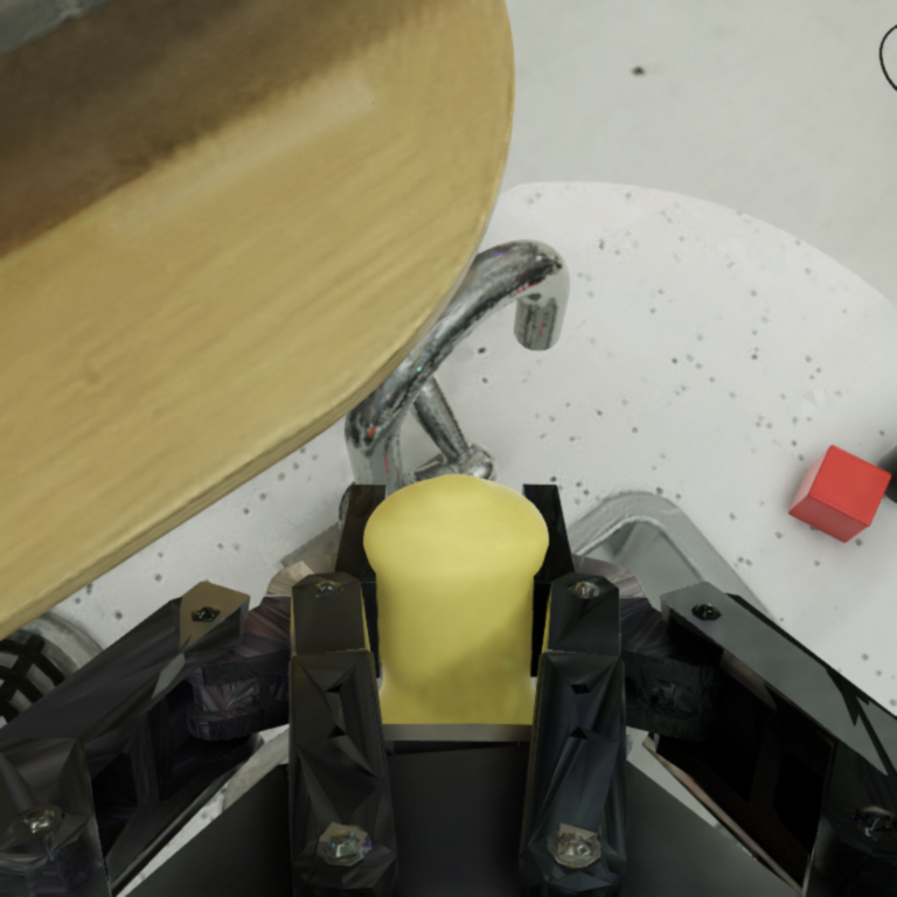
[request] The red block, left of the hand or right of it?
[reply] right
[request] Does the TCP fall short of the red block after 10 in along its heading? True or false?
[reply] False.
